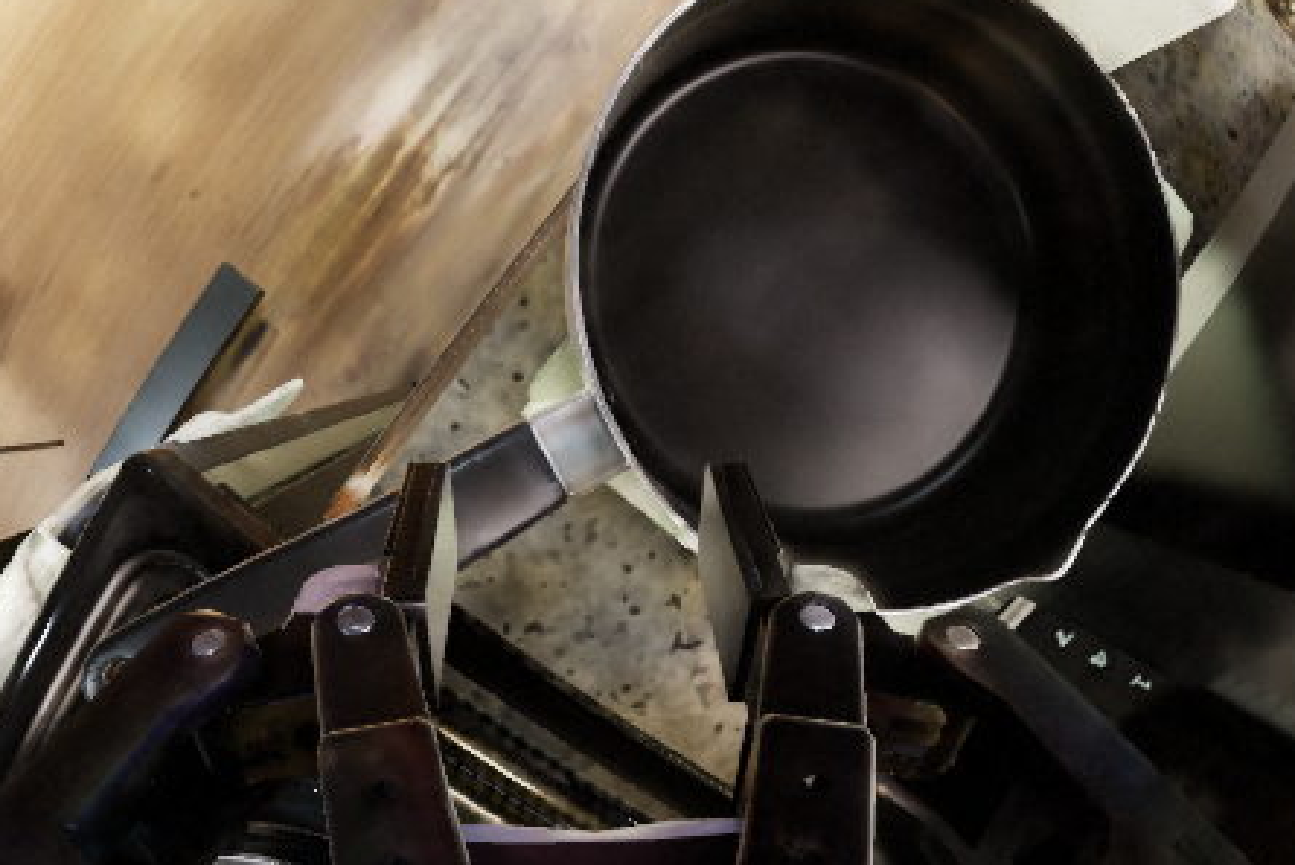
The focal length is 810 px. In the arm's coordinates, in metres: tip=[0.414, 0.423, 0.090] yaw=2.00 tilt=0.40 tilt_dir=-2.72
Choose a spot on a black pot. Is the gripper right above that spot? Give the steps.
Black pot: pixel (921, 307)
Where the gripper would land: (562, 442)
Error right in the picture: about 0.145 m
Error up in the picture: about 0.046 m
Picture right, in the arm's axes = (cos(yaw), sin(yaw)) = (cos(2.00), sin(2.00)) = (-0.416, 0.909)
Picture up, in the arm's axes = (-sin(yaw), cos(yaw)) = (-0.909, -0.416)
Move = error right * picture right + error up * picture up = 0.145 * (-0.416, 0.909) + 0.046 * (-0.909, -0.416) = (-0.102, 0.113) m
New position = tip + move = (0.414, 0.423) + (-0.102, 0.113) = (0.312, 0.536) m
Distance to move = sqrt((-0.102)^2 + 0.113^2) = 0.152 m
Lined up (within 0.02 m)? 0.152 >= 0.02, so no
